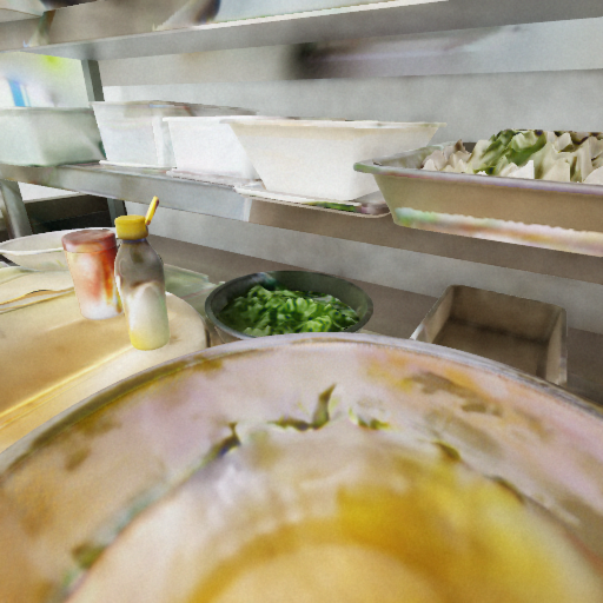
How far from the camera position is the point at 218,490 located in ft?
0.998

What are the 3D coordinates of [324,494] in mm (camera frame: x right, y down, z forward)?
(19, 160, 322)

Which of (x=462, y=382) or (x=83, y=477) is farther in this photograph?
(x=462, y=382)

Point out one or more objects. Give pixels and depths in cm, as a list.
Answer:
- small bottle (141, 304): 43.2 cm

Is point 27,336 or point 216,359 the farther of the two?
point 27,336

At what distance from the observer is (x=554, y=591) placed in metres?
0.248

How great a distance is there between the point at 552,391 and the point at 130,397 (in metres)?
0.284

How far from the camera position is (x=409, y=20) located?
49.1cm

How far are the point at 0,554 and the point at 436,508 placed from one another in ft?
0.925

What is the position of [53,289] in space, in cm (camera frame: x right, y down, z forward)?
(-37.6, -1.9, 58.8)

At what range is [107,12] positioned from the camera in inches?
19.15

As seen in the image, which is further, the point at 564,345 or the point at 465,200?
the point at 564,345

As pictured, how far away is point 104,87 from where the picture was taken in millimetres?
996

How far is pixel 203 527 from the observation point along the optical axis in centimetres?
28.8

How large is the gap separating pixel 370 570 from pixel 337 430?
0.335 feet

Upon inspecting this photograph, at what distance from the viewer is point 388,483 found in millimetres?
322

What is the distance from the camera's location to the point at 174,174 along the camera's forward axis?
54.1 centimetres

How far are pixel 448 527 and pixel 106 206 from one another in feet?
3.625
